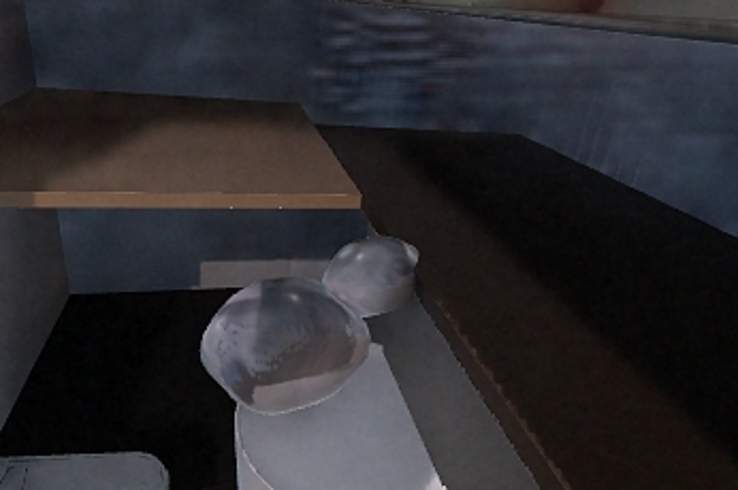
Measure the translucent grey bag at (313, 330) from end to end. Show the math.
Actual size ≈ 18.4 cm
Endpoints: (209, 374), (413, 289)
Size in the image = √((413 - 209)² + (374 - 289)²) = 221 px
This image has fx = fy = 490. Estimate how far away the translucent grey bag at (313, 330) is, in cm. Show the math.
Depth = focal length · actual size / size in the image = 490 · 18.4 / 221 = 40.8 cm
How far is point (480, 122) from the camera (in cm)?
112.0
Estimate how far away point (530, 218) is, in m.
0.583
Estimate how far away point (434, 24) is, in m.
1.069
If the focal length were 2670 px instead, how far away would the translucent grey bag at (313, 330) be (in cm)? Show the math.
Depth = focal length · actual size / size in the image = 2670 · 18.4 / 221 = 222.3 cm
